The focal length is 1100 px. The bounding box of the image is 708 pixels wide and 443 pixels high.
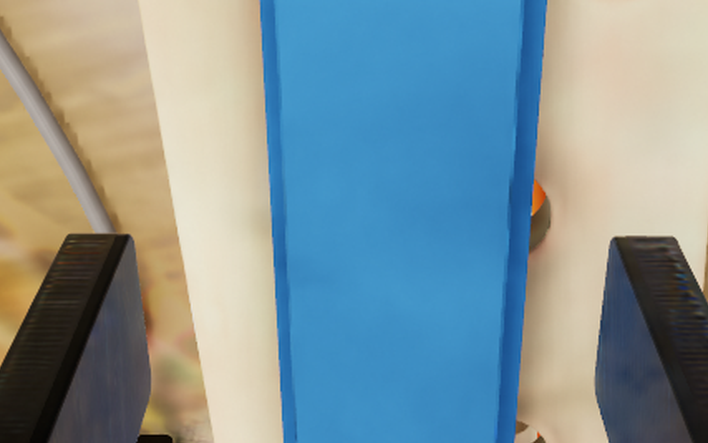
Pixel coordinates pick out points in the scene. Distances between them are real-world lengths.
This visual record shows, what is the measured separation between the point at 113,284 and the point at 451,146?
1.58 inches

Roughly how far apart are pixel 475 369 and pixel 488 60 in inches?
1.61

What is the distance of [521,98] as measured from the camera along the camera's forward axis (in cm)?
12.4

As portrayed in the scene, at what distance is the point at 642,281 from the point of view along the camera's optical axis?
0.107 meters

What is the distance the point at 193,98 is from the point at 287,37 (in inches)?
0.98

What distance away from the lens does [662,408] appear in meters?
0.095

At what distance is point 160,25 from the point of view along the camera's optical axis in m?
0.136

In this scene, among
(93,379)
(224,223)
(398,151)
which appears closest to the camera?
(93,379)

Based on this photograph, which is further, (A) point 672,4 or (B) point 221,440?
(B) point 221,440

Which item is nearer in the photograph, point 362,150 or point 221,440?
point 362,150

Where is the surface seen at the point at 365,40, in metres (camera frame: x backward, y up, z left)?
(-0.118, 0.019, -0.001)

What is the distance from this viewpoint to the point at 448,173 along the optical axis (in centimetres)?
12.5

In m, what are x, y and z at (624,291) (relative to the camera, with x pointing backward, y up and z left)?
(-0.110, -0.007, -0.027)

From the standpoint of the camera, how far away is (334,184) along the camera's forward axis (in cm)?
12.7

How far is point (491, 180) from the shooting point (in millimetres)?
125

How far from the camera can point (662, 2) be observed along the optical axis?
5.00 inches
